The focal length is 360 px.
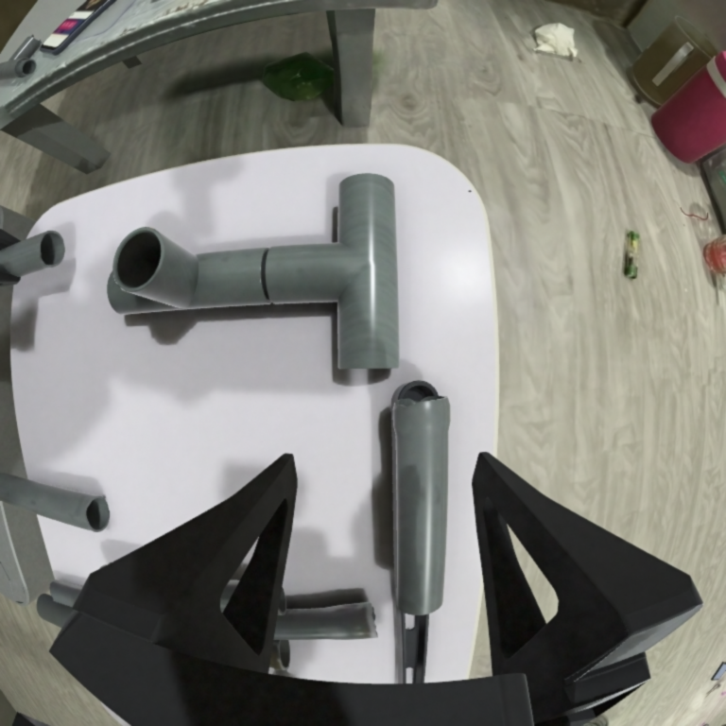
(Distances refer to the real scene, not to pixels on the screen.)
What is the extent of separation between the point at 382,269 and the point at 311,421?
0.304 feet

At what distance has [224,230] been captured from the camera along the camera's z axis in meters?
0.205

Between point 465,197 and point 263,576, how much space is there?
0.219 metres

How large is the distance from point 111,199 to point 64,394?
15.4 cm

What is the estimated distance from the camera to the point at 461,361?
0.654 ft

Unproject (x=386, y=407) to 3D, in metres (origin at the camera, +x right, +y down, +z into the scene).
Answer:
(0.013, 0.025, 0.200)

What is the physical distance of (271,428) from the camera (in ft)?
0.664

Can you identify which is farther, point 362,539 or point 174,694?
point 362,539

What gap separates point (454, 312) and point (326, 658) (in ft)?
0.840

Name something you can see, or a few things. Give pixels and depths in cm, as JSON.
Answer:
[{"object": "grey pipe fitting", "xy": [167, 280], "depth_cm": 14.7}, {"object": "grey tee", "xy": [373, 251], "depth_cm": 17.0}]

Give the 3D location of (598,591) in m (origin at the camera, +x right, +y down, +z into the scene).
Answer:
(0.036, 0.035, 0.039)

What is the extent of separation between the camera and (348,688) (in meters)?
0.031

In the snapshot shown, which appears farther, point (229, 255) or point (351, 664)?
point (351, 664)

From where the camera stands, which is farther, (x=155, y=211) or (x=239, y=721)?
(x=155, y=211)

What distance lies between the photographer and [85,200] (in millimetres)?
211

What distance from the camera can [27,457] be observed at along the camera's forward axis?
210mm

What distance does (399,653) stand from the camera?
0.629 ft

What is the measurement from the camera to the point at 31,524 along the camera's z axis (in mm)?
266
